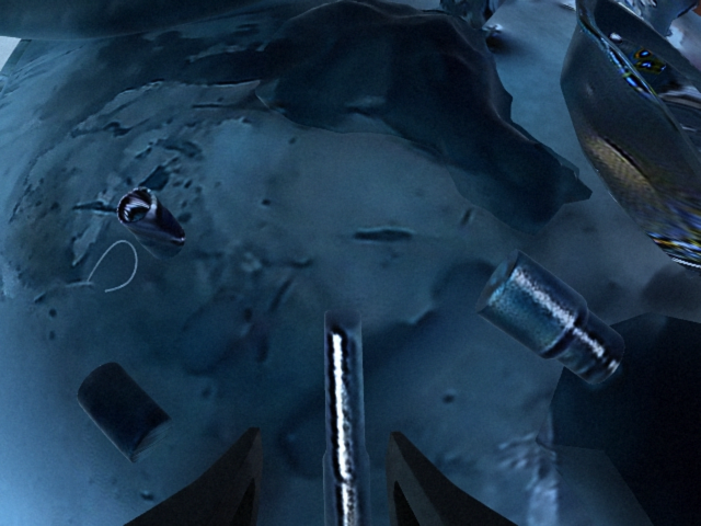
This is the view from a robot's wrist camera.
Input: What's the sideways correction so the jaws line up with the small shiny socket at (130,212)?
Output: 7.5 centimetres to the left
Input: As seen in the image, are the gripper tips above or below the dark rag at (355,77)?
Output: below
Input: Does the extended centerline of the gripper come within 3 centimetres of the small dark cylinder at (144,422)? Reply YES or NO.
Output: NO
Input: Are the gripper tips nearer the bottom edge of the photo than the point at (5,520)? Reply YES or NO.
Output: NO
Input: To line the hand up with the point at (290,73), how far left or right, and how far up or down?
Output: 1.6 centimetres to the left and 12.0 centimetres up
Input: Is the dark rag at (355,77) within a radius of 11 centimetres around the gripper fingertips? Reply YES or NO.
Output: NO
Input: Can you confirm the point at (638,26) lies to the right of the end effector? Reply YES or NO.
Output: YES
